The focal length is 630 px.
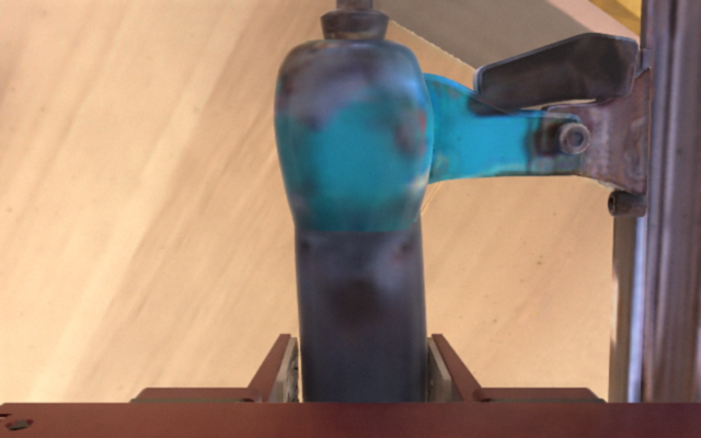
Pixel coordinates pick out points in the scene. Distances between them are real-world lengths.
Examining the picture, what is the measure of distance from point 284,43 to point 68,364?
0.191m

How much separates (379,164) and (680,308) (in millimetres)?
93

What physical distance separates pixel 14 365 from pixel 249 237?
0.131 metres

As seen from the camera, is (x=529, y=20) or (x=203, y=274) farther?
(x=529, y=20)

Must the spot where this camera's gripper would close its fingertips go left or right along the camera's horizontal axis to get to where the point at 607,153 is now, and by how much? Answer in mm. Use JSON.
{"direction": "right", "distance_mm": 66}

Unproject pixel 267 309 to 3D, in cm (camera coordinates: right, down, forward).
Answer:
(-4.3, 4.7, 32.4)

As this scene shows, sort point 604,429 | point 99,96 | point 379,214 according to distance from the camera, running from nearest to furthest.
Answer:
1. point 604,429
2. point 379,214
3. point 99,96

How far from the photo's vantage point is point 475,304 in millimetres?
357

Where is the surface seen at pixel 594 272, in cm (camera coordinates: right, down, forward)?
(14.2, 3.1, 36.5)

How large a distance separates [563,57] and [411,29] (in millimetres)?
784

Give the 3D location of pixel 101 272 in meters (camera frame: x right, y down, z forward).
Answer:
(-0.117, 0.025, 0.295)

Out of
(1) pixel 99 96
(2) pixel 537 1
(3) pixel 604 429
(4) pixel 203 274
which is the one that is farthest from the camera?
(2) pixel 537 1

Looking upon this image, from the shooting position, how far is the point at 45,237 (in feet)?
0.924

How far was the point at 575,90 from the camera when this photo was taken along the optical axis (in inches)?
6.52

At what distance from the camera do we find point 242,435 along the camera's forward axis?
0.343 feet

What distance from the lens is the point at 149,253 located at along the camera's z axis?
0.296 metres

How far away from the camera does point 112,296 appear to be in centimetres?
30.2

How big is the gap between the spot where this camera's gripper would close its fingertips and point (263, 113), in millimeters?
130

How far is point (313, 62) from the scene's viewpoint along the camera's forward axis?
0.510 feet

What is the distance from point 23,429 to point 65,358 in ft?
0.735

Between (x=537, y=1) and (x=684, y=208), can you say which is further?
(x=537, y=1)

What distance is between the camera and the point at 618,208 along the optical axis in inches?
6.70

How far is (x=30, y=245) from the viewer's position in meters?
0.282

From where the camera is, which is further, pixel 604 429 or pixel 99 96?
pixel 99 96

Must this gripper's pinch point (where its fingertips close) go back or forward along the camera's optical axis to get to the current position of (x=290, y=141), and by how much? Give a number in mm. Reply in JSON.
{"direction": "back", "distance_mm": 43}

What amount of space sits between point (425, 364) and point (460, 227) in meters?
0.163

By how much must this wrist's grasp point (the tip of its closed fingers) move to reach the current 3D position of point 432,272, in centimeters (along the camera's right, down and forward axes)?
(4.1, -2.0, 14.0)
